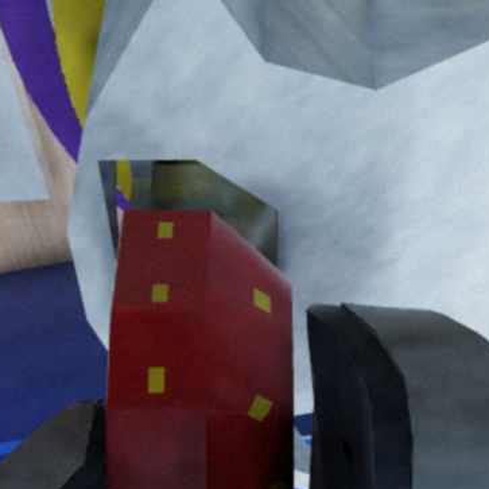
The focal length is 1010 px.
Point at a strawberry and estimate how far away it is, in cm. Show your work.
Position in the image: (212, 407)
Endpoints: (107, 374), (293, 374)
Size in the image = 293 − 107 = 186 px
Physical size ≈ 2.0 cm
Distance = focal length × physical size / size in the image = 1010 × 2.0 / 186 = 10.9 cm
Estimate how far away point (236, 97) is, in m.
0.111
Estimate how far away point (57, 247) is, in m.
0.341
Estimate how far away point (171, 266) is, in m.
0.108
